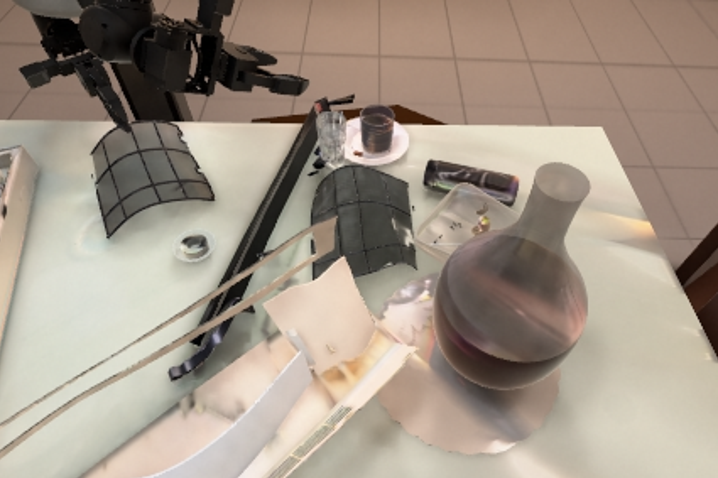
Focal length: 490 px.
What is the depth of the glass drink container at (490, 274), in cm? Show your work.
True size ~ 21.5 cm
Edge pixels: (439, 273), (582, 277)
Size in the image = sqrt((582 - 439)**2 + (277 - 273)**2) = 143 px
Distance from the camera = focal length * true size / size in the image = 490 * 21.5 / 143 = 73.7 cm
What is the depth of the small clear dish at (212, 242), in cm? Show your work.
True size ~ 8.5 cm
Edge pixels: (172, 244), (215, 244)
Size in the image = 215 - 172 = 43 px
Distance from the camera = focal length * true size / size in the image = 490 * 8.5 / 43 = 96.9 cm
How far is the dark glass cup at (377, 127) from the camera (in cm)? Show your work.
True size ~ 12.2 cm
Edge pixels: (377, 104), (377, 153)
Size in the image = 153 - 104 = 49 px
Distance from the camera = focal length * true size / size in the image = 490 * 12.2 / 49 = 122.0 cm
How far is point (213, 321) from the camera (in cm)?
77.0
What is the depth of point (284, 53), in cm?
284.2
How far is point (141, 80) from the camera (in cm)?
143.8
